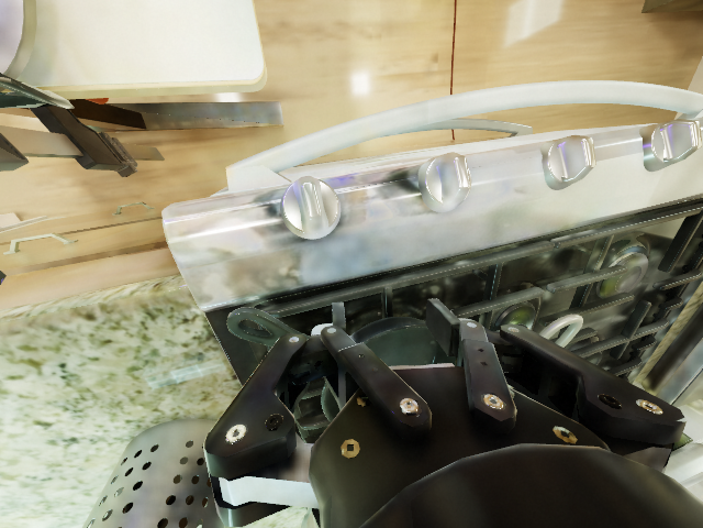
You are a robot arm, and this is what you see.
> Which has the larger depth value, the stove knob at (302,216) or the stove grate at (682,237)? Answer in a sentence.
Comparing the stove grate at (682,237) and the stove knob at (302,216), the more distant object is the stove grate.
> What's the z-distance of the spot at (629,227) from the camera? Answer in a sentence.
In this image, the depth of the spot at (629,227) is roughly 27.9 cm.
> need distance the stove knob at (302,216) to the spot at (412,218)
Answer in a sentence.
The estimated distance from the spot at (412,218) to the stove knob at (302,216) is 9.9 cm.
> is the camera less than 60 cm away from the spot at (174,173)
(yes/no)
no
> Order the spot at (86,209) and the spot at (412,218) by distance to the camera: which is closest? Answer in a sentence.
Looking at the spot at (86,209) and the spot at (412,218), what sits nearer the lens is the spot at (412,218).
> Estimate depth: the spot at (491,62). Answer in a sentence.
The range from the camera to the spot at (491,62) is 101.0 cm.
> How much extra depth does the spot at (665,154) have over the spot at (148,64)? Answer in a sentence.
The depth gap between the spot at (148,64) and the farther spot at (665,154) is 8.1 cm.
